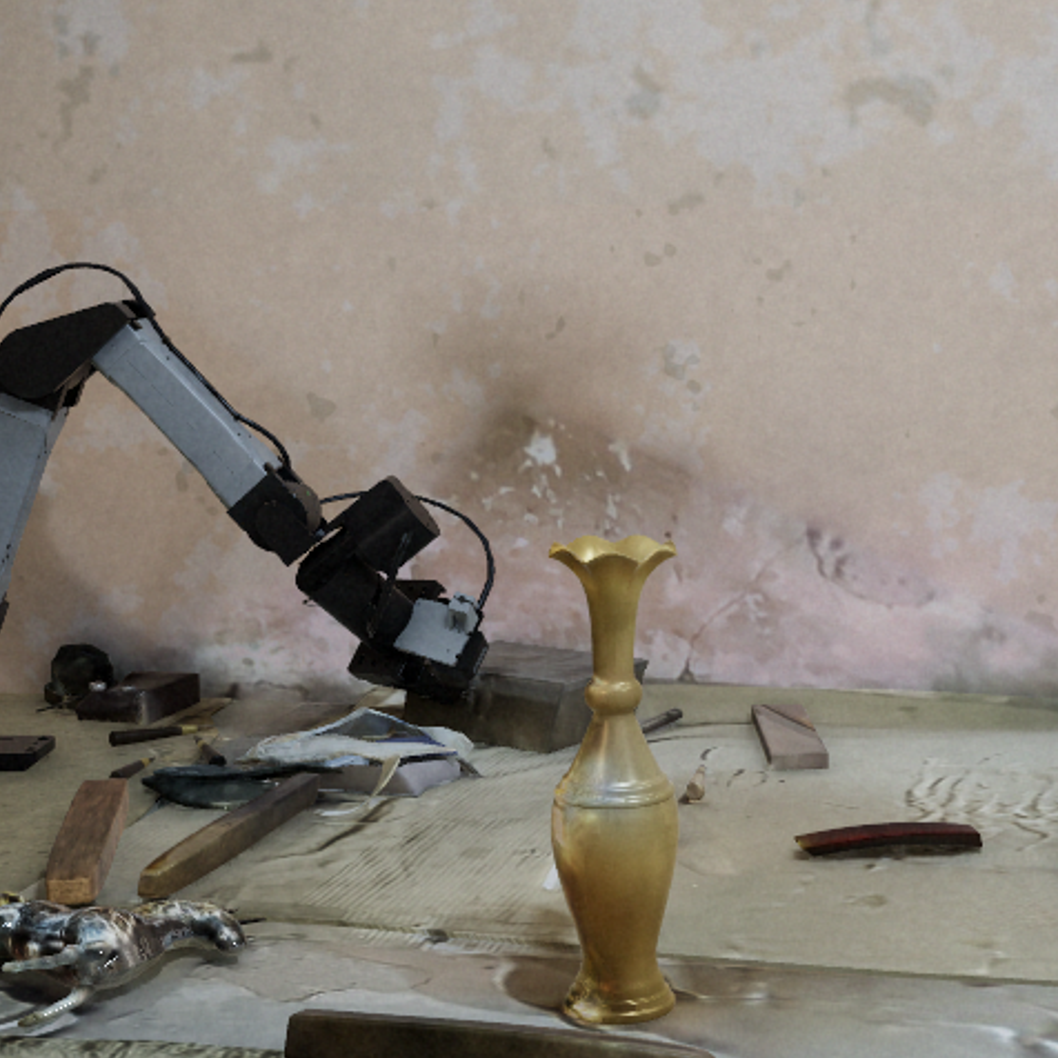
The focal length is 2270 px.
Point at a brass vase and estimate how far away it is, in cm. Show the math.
Position in the image: (605, 781)
Endpoints: (613, 542), (617, 1024)
Size in the image = sqrt((617 - 613)^2 + (1024 - 542)^2) = 482 px
Physical size ≈ 30.1 cm
Distance = focal length * physical size / size in the image = 2270 * 30.1 / 482 = 141.8 cm
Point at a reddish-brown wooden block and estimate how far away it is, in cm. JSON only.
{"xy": [92, 823], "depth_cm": 175.6}
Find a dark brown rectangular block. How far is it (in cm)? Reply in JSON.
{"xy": [174, 687], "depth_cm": 226.4}
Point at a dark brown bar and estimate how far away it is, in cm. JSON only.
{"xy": [365, 1039], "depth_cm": 131.0}
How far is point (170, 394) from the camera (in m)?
2.006
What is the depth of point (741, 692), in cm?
224.6
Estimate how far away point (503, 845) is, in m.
1.789
